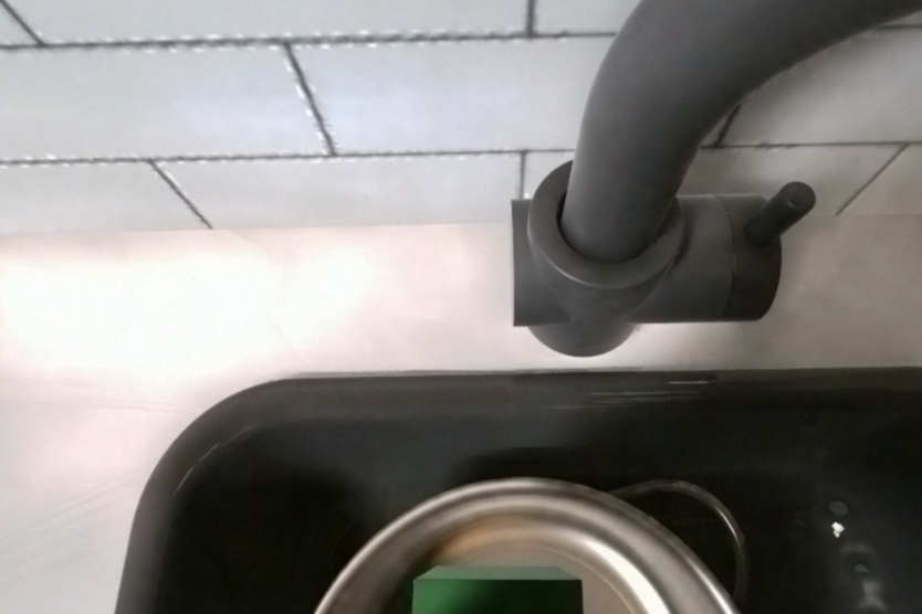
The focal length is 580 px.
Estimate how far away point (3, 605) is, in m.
0.146
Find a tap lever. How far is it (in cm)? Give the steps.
Position in the image: (763, 241)
Edge pixels: (763, 199), (764, 315)
Size in the image = sqrt((764 - 763)^2 + (315 - 199)^2) = 116 px
Real size ≈ 2.8 cm
Distance from the camera = focal length * real size / size in the image = 580 * 2.8 / 116 = 14.0 cm
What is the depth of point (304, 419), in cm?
15.9
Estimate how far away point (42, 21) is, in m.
0.112
